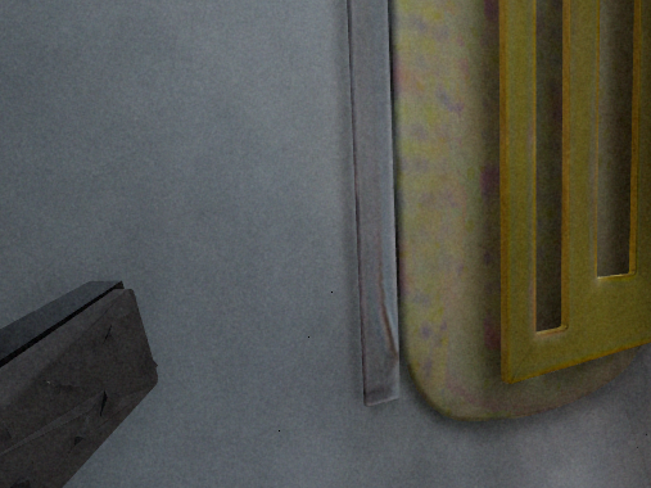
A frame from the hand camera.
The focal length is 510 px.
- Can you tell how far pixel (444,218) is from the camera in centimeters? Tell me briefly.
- The range from the camera to pixel (444,218) is 17cm.
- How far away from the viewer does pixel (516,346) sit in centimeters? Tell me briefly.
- The depth of pixel (516,346) is 16cm.
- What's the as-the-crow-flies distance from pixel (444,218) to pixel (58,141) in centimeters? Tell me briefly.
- The actual distance between pixel (444,218) and pixel (58,141) is close to 10cm.
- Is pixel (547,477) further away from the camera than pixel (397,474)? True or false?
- true
